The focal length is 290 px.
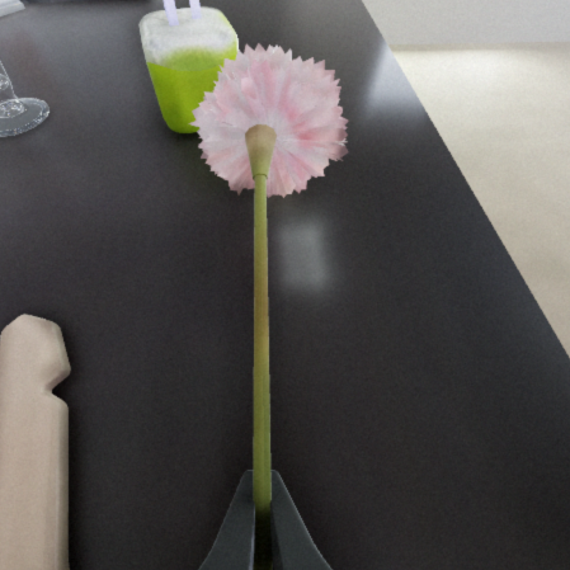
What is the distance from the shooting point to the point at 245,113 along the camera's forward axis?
112 millimetres

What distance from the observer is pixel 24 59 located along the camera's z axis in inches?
9.94

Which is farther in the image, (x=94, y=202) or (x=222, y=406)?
(x=94, y=202)

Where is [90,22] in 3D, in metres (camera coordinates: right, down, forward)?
(-0.251, -0.338, 0.303)

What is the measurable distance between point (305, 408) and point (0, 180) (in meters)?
0.246

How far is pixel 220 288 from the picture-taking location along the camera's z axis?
5.96 inches

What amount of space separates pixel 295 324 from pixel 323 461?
5.5cm

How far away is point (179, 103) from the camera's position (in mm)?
182

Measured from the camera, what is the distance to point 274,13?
0.337 m

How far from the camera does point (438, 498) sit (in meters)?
0.122

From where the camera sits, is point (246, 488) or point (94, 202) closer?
point (246, 488)

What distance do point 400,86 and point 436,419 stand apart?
0.276m

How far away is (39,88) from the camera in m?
0.228

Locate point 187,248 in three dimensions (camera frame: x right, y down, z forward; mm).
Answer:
(-59, -23, 161)

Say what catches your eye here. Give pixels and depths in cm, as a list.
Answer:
- pink flower (301, 123): 11.6 cm
- beige wooden hanger (32, 481): 10.2 cm

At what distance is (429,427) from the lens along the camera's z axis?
5.22 inches

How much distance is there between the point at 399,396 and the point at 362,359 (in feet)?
0.065

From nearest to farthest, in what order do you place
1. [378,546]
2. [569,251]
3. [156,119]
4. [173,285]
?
[378,546] → [173,285] → [156,119] → [569,251]
